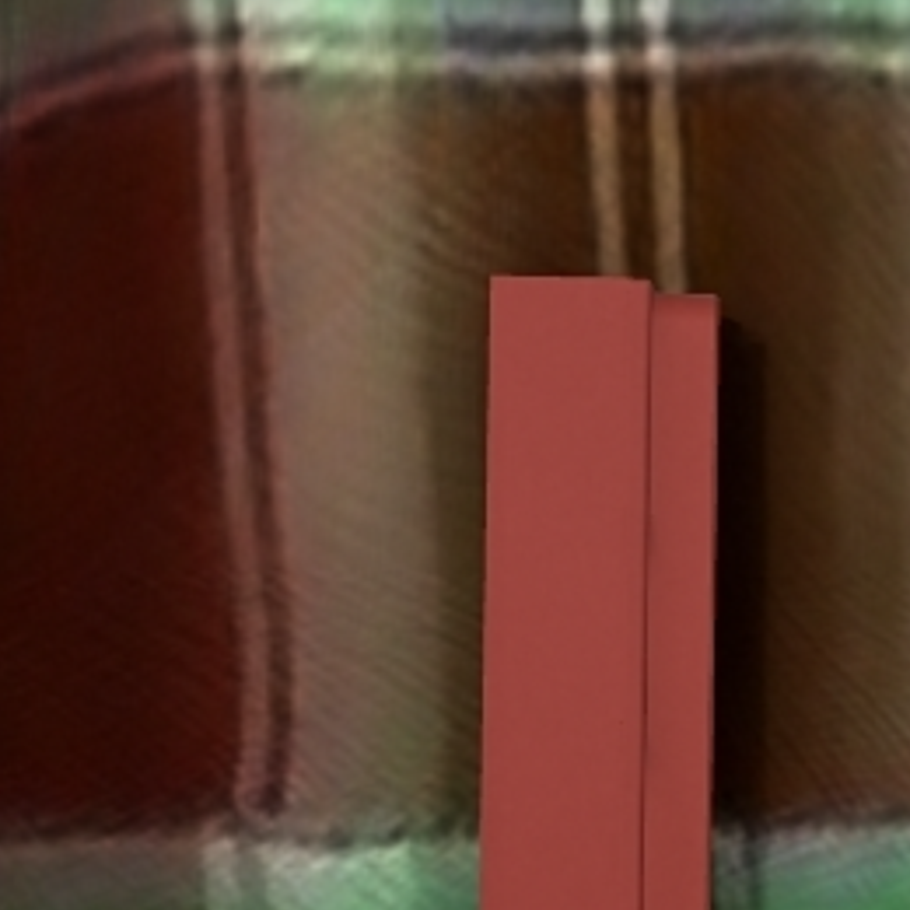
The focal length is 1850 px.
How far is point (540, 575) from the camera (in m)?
0.15
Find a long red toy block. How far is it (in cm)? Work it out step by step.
Pixel: (593, 859)
Opposite edges: (483, 689), (713, 693)
Span in the image = √((713 - 483)² + (693 - 689)²) = 230 px
Physical span ≈ 1.9 cm
Depth = focal length × physical span / span in the image = 1850 × 1.9 / 230 = 15.3 cm
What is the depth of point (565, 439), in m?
0.15
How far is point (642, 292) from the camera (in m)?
0.15
